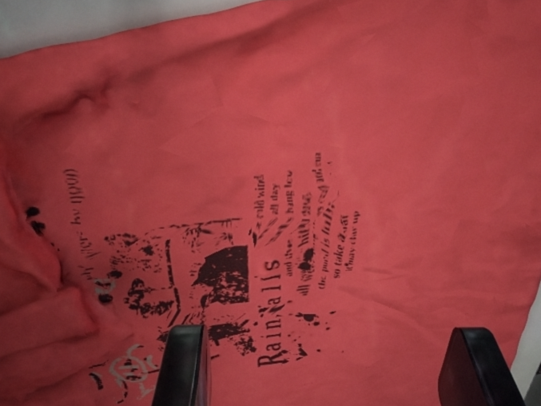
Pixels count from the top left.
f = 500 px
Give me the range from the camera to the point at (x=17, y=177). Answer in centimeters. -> 26.8 cm.
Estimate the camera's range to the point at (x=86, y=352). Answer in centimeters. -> 34.1 cm.
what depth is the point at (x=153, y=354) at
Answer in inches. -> 14.0 in.
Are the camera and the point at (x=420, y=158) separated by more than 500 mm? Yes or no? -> No.
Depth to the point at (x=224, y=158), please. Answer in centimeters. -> 28.1 cm.
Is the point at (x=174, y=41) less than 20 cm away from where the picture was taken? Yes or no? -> No.
